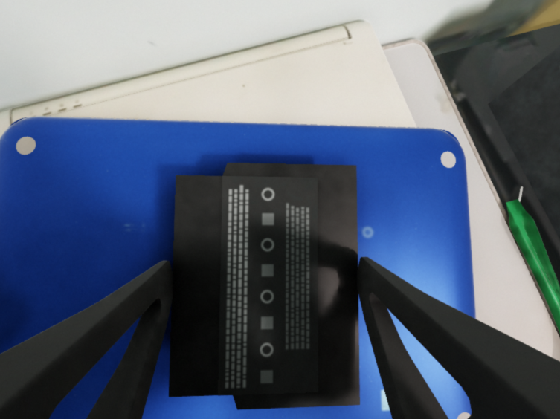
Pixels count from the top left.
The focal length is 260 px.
At what distance from the camera does the surface at (417, 131) appear?
A) 24 cm
B) 15 cm
B
For this image, is the camera closer to the surface at (82, 322) or not, when compared with the black laptop component seen at (260, 328)?
A) Yes
B) No
A
what is distance of the surface at (27, 119) to the camera
A) 25 cm
B) 14 cm
B
Let me know the depth of the surface at (263, 346).
A) 7 cm
B) 11 cm
B
